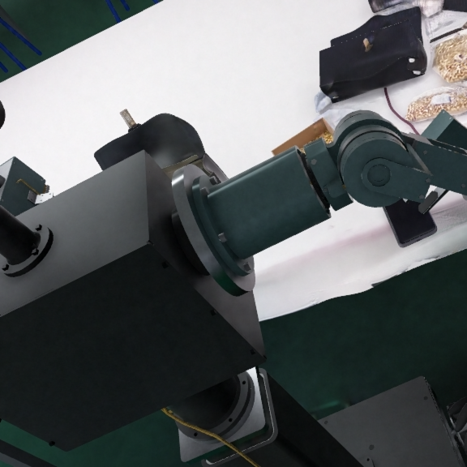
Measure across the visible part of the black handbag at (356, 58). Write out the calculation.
Physical size ≈ 27.4 cm
Edge pixels: (319, 70), (422, 38)
Size in pixels = √((422 - 319)² + (70 - 38)²) = 108 px
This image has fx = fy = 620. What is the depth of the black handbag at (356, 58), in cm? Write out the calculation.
Depth = focal length × physical size / size in pixels = 620 × 27.4 / 108 = 157.3 cm
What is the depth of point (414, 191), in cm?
64.2
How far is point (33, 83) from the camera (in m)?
2.40
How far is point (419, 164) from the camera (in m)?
0.67
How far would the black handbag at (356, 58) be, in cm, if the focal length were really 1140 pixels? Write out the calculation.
Depth = focal length × physical size / size in pixels = 1140 × 27.4 / 108 = 289.2 cm
